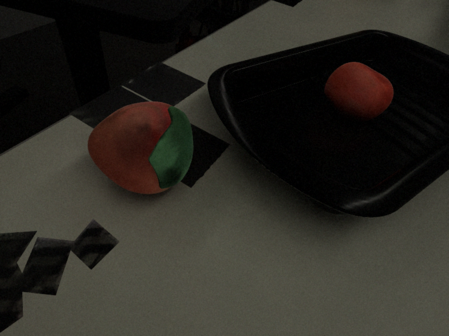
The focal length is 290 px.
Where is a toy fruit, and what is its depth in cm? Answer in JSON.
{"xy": [145, 142], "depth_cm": 14.0}
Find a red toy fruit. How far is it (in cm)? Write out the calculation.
Position in the image: (366, 88)
Endpoints: (330, 75), (385, 109)
Span in pixels = √((385 − 330)² + (109 − 75)²) = 65 px
Physical span ≈ 4.9 cm
Depth = focal length × physical span ÷ span in pixels = 290 × 4.9 ÷ 65 = 21.9 cm
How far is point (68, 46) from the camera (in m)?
0.68
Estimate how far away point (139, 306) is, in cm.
13.1
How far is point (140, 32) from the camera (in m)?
0.32
